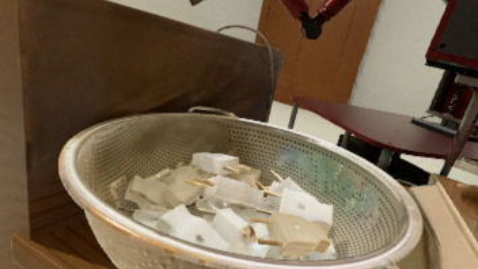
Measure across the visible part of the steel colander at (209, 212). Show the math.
Physical size ~ 17.1 cm
Endpoints: (62, 182), (409, 253)
Size in pixels = sqrt((409 - 62)**2 + (253 - 182)**2) = 354 px
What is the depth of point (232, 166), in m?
0.282
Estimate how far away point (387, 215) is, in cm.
22.5
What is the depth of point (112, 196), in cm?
23.6
